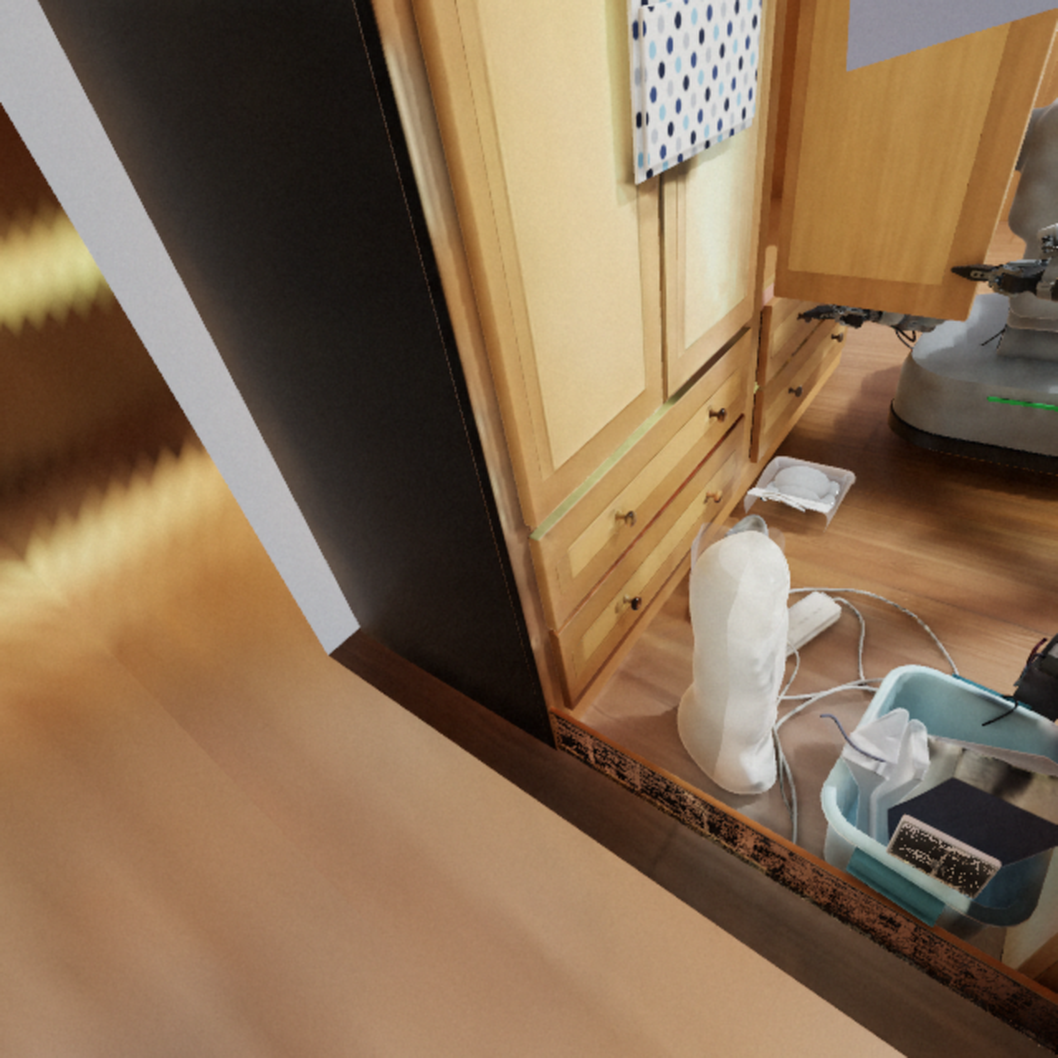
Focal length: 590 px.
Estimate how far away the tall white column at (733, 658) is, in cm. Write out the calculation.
True size ~ 13.3 cm
Edge pixels: (692, 655), (785, 662)
Apparent size = sqrt((785 - 692)**2 + (662 - 655)**2) = 93 px
Depth = focal length * true size / apparent size = 590 * 13.3 / 93 = 84.4 cm
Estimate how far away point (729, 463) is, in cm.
136.6
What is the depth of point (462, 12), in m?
0.487
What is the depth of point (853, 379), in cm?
197.1
